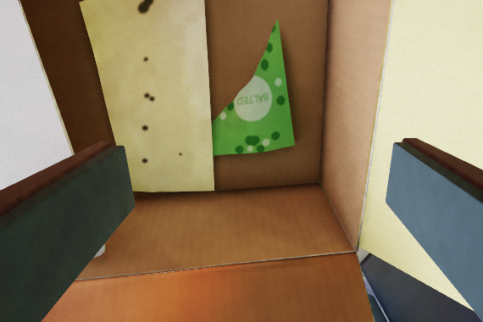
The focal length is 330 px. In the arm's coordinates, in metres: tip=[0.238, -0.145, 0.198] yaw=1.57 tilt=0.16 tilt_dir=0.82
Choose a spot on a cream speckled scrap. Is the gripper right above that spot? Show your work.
Cream speckled scrap: pixel (176, 147)
Spot straight below the gripper: (232, 66)
Offset right in the picture ≈ -0.056 m
Offset up in the picture ≈ -0.069 m
Picture right, in the arm's axes = (cos(yaw), sin(yaw)) = (cos(1.57), sin(1.57)) = (0.001, 1.000)
Picture up, in the arm's axes = (-sin(yaw), cos(yaw)) = (-1.000, 0.001)
Move = offset right · picture right + offset up · picture up = -0.056 · (0.001, 1.000) + (-0.069) · (-1.000, 0.001) = (0.069, -0.056) m
Goal = tip + move = (0.238, -0.145) + (0.069, -0.056) = (0.307, -0.201) m
Length of the move = √(0.069² + (-0.056)²) = 0.089 m
Lined up (within 0.02 m)? 0.089 ≥ 0.02, so no
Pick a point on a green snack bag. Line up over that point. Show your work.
Green snack bag: pixel (252, 132)
Spot straight below the gripper: (232, 66)
Offset right in the picture ≈ 0.014 m
Offset up in the picture ≈ -0.058 m
Picture right, in the arm's axes = (cos(yaw), sin(yaw)) = (cos(1.57), sin(1.57)) = (0.001, 1.000)
Picture up, in the arm's axes = (-sin(yaw), cos(yaw)) = (-1.000, 0.001)
Move = offset right · picture right + offset up · picture up = 0.014 · (0.001, 1.000) + (-0.058) · (-1.000, 0.001) = (0.058, 0.014) m
Goal = tip + move = (0.238, -0.145) + (0.058, 0.014) = (0.296, -0.131) m
Length of the move = √(0.058² + 0.014²) = 0.060 m
Already lined up (within 0.02 m)? 0.060 ≥ 0.02, so no
